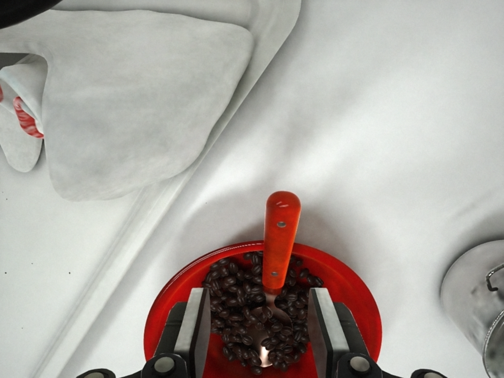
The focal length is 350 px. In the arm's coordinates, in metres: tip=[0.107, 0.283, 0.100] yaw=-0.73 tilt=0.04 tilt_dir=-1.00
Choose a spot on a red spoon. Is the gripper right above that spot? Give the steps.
Red spoon: pixel (279, 218)
Going straight down, the gripper lands at: (248, 200)
Offset right in the picture ≈ 0.013 m
Offset up in the picture ≈ 0.022 m (measured in the arm's xy plane; from this camera angle, the point appears below the landing spot)
Picture right, in the arm's axes = (cos(yaw), sin(yaw)) = (cos(-0.73), sin(-0.73)) = (0.745, -0.667)
Picture up, in the arm's axes = (-sin(yaw), cos(yaw)) = (0.667, 0.745)
Move = offset right * picture right + offset up * picture up = 0.013 * (0.745, -0.667) + 0.022 * (0.667, 0.745) = (0.024, 0.008) m
Target = tip + move = (0.107, 0.283) + (0.024, 0.008) = (0.131, 0.291) m
Distance to move = sqrt(0.024^2 + 0.008^2) = 0.025 m
Lined up (within 0.02 m)? 0.025 >= 0.02, so no
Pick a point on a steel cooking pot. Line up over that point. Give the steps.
Steel cooking pot: pixel (482, 277)
Going straight down, the gripper lands at: (248, 200)
Offset right in the picture ≈ 0.170 m
Offset up in the picture ≈ -0.052 m
Picture right, in the arm's axes = (cos(yaw), sin(yaw)) = (cos(-0.73), sin(-0.73)) = (0.745, -0.667)
Picture up, in the arm's axes = (-sin(yaw), cos(yaw)) = (0.667, 0.745)
Move = offset right * picture right + offset up * picture up = 0.170 * (0.745, -0.667) + (-0.052) * (0.667, 0.745) = (0.092, -0.152) m
Target = tip + move = (0.107, 0.283) + (0.092, -0.152) = (0.199, 0.131) m
Distance to move = sqrt(0.092^2 + (-0.152)^2) = 0.178 m
Lined up before the move (within 0.02 m)? 0.178 >= 0.02, so no
